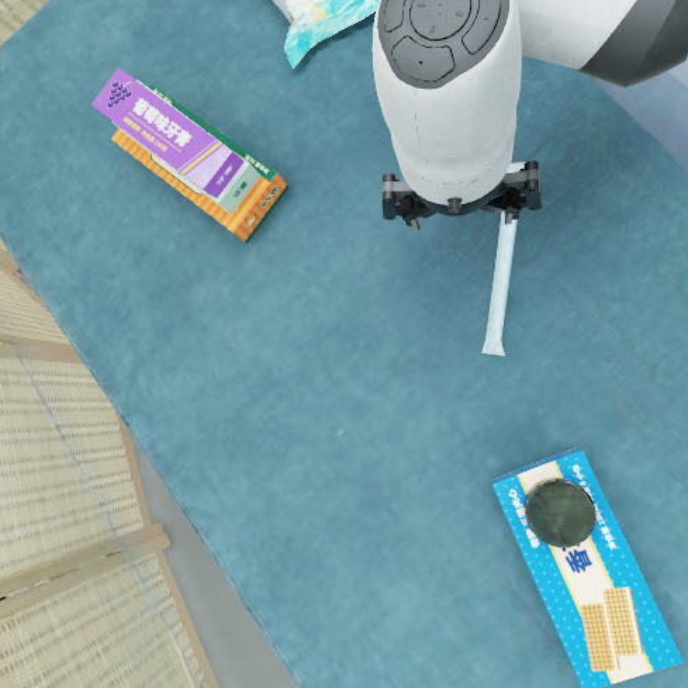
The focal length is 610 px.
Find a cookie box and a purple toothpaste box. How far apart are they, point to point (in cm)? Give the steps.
Cookie box: at (591, 593), depth ≈ 58.9 cm
Purple toothpaste box: at (169, 139), depth ≈ 67.7 cm
Gap across the image ≈ 63.2 cm
Depth gap = 67.7 - 58.9 = 8.8 cm
Distance = √(gap across the image² + depth gap²) = √(63.2² + 8.8²) = 63.8 cm
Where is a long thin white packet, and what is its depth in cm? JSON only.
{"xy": [494, 320], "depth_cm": 68.2}
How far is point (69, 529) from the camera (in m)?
1.28
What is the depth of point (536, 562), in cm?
60.4
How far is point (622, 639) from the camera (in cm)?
57.8
